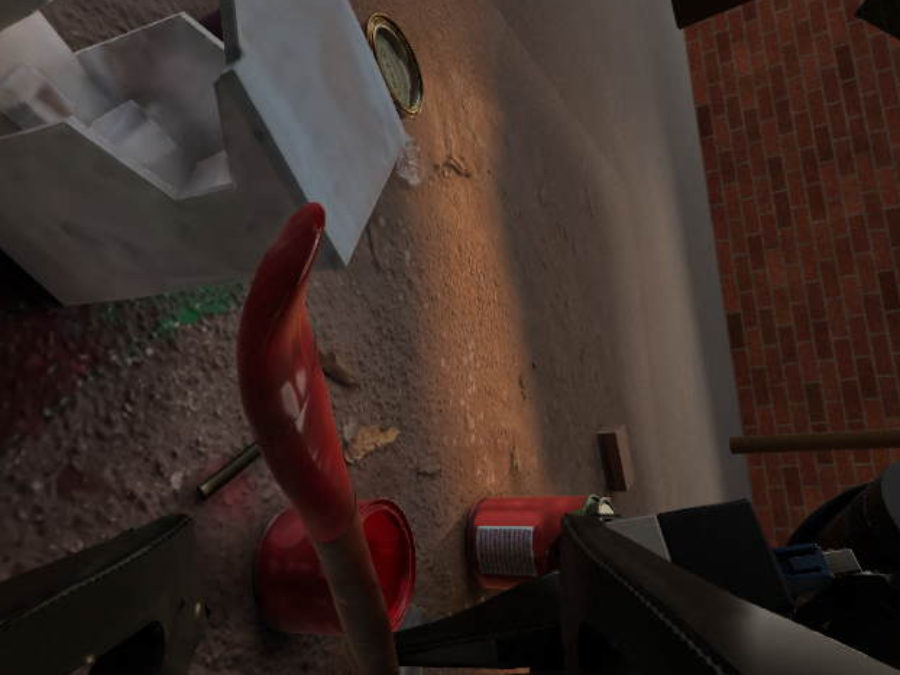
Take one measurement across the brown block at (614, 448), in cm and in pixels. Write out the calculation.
Actual span ~ 11.1 cm
Opposite edges: (610, 425), (622, 491)
Span in pixels = sqrt((622 - 610)**2 + (491 - 425)**2) = 67 px
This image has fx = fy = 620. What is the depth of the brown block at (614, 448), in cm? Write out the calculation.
Distance = focal length * actual span / span in pixels = 620 * 11.1 / 67 = 102.7 cm
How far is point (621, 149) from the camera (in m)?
1.613
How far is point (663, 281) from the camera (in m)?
1.904
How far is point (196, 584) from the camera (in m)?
0.083
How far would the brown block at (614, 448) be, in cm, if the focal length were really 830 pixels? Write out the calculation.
Distance = focal length * actual span / span in pixels = 830 * 11.1 / 67 = 137.5 cm
